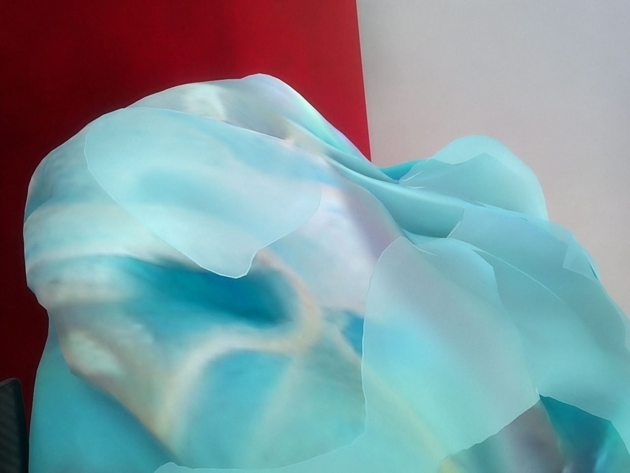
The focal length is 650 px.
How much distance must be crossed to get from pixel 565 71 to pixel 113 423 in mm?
276

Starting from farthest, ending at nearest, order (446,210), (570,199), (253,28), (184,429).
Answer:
(570,199) > (253,28) > (446,210) > (184,429)

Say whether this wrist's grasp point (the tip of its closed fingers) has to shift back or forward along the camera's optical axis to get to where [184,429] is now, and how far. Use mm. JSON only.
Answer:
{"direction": "back", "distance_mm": 22}

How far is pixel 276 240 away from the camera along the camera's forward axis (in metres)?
0.086

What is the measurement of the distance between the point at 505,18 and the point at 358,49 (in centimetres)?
7.5

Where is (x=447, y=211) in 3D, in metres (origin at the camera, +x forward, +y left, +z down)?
(0.125, -0.026, -0.005)

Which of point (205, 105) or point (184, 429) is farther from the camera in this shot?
point (205, 105)

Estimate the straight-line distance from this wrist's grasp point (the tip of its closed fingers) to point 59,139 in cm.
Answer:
11.1

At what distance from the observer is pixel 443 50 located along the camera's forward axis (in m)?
0.327

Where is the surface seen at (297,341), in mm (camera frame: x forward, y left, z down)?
(90, 2, 15)

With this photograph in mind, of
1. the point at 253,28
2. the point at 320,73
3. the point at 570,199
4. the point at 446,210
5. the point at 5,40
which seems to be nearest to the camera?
the point at 446,210

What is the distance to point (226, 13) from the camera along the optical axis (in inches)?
9.25

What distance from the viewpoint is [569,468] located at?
0.085m

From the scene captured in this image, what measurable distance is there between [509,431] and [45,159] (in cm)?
7.3

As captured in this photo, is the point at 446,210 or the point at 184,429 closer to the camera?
the point at 184,429

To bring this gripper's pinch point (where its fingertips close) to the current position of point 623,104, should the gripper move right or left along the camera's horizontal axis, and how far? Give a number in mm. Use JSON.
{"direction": "right", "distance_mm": 141}

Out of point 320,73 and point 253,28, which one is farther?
point 320,73

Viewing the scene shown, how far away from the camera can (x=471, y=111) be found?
33.3cm

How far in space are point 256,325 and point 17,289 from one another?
0.321 ft

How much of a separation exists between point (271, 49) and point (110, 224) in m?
0.191

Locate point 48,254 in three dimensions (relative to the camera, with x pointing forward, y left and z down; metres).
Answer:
(0.093, 0.038, 0.003)

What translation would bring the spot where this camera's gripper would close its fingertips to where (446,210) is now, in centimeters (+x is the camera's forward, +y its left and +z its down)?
(1.6, -2.3, -3.6)

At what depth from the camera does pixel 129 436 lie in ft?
0.316

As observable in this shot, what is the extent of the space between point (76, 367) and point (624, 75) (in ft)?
0.926

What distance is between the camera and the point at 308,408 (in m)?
0.086

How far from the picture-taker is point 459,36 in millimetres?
320

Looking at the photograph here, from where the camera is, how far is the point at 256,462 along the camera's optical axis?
0.271 ft
